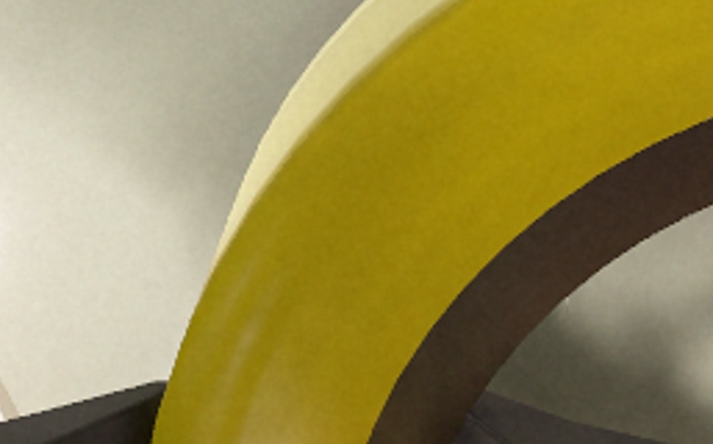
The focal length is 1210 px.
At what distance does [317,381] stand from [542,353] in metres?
0.066

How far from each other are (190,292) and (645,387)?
0.189 ft

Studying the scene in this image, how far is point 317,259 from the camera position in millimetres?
88

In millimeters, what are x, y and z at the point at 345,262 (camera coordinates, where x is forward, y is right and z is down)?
(88, -1, 3)

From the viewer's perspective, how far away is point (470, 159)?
0.279 feet

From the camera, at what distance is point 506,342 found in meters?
0.089

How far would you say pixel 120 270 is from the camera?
14.9 centimetres

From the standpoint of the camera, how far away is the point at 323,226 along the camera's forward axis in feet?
0.285

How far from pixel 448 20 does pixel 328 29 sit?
0.059 meters

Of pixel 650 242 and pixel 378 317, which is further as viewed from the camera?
pixel 650 242

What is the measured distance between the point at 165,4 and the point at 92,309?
0.129ft

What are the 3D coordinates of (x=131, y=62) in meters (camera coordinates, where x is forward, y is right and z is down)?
(0.141, -0.026, -0.019)

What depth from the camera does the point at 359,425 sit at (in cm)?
9.2

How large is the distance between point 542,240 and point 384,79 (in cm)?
1.6

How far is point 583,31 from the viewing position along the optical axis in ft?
0.269

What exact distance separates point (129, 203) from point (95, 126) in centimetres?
1.0

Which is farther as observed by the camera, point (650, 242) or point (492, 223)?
point (650, 242)

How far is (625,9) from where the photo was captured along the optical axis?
0.081 m

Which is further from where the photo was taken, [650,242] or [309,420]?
[650,242]

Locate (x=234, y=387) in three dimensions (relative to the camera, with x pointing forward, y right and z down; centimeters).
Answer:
(9.1, -0.9, 1.2)

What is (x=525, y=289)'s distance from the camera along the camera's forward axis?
3.47 inches
